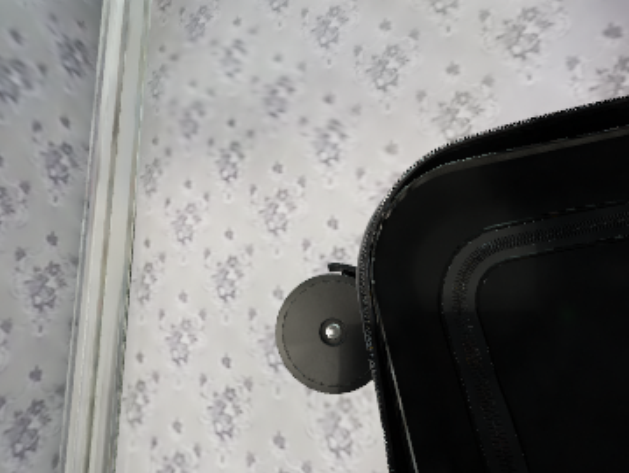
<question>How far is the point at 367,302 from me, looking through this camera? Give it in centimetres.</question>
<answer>13</answer>
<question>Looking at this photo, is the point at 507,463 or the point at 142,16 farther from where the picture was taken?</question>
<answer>point at 142,16</answer>
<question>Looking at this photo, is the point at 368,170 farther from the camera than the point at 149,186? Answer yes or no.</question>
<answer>no</answer>
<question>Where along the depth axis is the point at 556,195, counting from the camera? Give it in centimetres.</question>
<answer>15</answer>
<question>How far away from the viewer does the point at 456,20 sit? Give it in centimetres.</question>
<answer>34</answer>
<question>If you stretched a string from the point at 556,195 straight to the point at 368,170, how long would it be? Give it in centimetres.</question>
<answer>20</answer>
